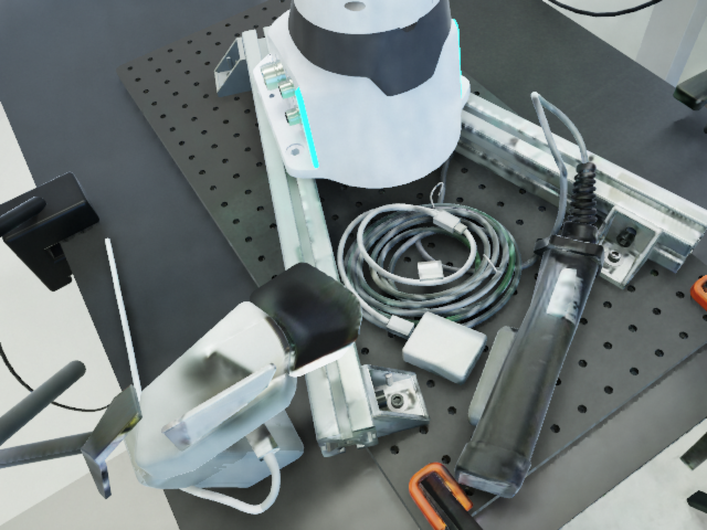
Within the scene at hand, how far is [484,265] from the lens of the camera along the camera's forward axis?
48.8 centimetres

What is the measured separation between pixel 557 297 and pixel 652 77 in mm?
343

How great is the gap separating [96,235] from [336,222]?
0.762ft

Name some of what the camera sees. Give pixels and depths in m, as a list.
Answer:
- white charger [461,348]: 0.443 m
- electronic equipment [259,348]: 0.328 m

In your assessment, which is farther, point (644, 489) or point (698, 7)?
point (698, 7)

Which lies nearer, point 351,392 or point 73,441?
point 73,441

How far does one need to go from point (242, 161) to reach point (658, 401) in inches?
16.48

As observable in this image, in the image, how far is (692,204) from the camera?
472mm

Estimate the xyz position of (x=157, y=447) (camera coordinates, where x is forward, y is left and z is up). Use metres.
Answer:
(0.302, 0.097, -0.091)

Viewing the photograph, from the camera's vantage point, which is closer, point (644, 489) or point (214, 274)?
point (214, 274)

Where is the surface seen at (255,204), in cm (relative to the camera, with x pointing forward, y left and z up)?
(56.6, 9.1, 5.6)

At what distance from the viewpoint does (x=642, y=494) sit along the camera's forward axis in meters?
1.07

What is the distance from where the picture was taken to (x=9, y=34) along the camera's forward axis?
785 millimetres

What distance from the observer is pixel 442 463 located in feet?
1.37

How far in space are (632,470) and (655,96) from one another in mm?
387

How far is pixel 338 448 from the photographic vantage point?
41.9cm

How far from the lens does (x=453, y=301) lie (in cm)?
48.9

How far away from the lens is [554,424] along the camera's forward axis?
16.83 inches
